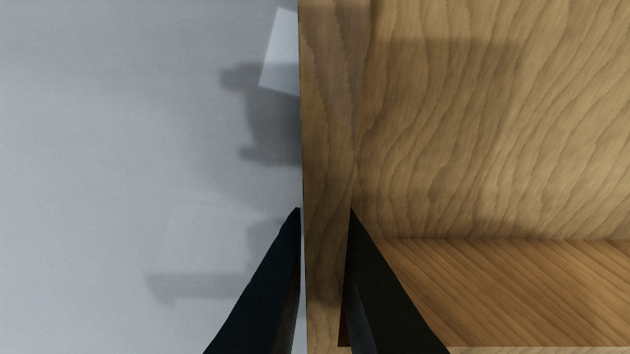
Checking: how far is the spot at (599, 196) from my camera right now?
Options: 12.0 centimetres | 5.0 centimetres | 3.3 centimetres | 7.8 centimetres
12.0 centimetres
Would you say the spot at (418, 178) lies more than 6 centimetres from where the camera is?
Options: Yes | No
Yes
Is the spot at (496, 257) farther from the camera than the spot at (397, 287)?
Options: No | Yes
Yes
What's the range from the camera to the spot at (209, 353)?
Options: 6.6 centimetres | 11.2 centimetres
6.6 centimetres
